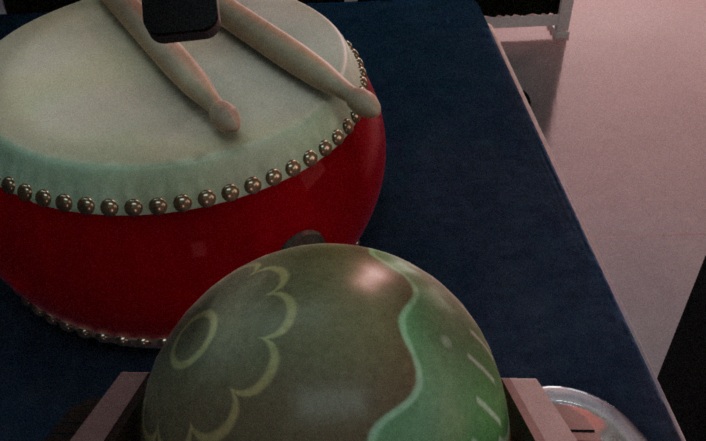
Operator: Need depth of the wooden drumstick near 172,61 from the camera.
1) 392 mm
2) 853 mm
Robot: 1) 392 mm
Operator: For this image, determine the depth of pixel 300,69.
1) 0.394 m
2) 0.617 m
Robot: 1) 0.394 m
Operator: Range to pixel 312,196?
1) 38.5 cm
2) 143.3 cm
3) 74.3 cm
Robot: 1) 38.5 cm
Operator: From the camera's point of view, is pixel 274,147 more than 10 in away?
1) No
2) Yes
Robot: 2) Yes
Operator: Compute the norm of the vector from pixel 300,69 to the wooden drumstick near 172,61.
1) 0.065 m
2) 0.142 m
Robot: 1) 0.065 m
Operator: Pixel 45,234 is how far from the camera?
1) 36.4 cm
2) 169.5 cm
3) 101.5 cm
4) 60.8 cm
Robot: 1) 36.4 cm
